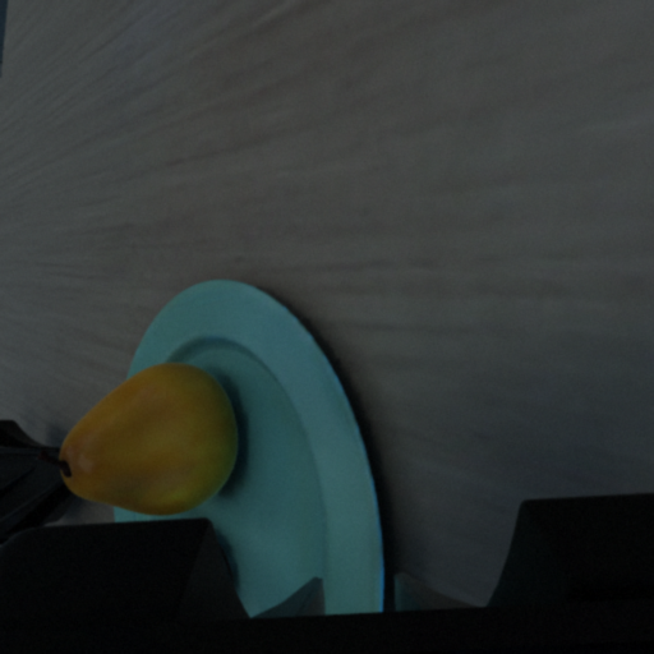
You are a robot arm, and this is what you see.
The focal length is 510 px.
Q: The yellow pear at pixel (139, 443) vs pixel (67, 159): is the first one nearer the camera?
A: Yes
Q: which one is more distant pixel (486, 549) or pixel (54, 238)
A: Pixel (54, 238)
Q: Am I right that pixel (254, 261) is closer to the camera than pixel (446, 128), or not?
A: No
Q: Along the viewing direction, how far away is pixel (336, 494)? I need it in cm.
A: 20.9cm
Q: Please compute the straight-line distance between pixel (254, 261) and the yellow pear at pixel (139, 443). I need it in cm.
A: 11.1cm
